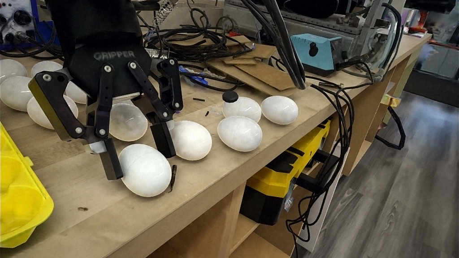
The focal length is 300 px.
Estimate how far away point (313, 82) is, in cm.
73.1
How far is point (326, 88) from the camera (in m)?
0.706
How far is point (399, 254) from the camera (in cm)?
153.9
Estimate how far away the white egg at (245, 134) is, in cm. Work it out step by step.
True size ≈ 6.0 cm
Opposite edges: (217, 125), (261, 140)
Size in pixels = √((261 - 217)² + (140 - 125)²) = 46 px
Distance = focal length · true size / size in pixels = 300 · 6.0 / 46 = 39.1 cm
